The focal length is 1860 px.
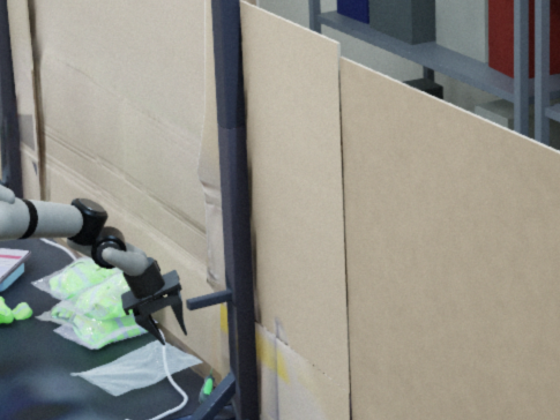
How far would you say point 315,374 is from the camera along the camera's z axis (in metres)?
2.86

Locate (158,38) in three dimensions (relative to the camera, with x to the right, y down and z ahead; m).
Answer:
(-0.212, -0.301, 3.252)

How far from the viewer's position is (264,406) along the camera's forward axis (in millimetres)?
3053

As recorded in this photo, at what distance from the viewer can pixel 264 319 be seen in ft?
9.84

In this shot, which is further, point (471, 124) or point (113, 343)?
point (113, 343)

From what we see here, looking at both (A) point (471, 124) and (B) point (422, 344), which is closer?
(A) point (471, 124)

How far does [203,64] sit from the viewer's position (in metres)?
3.09

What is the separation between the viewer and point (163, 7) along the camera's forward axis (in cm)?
320.3

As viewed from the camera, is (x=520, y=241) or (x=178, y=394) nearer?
(x=520, y=241)

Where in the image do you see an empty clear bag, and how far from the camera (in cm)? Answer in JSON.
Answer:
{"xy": [126, 375], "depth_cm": 320.6}

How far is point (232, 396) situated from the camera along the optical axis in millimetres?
3057

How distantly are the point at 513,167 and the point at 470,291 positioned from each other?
218 mm

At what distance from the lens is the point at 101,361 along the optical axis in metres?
3.29

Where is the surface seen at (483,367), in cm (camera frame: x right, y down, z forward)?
(26.3, 20.4, 241.6)

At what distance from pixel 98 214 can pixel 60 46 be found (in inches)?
31.19

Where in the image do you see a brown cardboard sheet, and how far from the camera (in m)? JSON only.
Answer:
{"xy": [276, 102], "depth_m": 2.792}

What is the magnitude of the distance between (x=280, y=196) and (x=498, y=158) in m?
0.63

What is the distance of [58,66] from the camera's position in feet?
12.27

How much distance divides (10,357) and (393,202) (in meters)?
1.05

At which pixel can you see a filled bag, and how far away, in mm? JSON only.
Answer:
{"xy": [84, 327], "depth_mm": 3347}
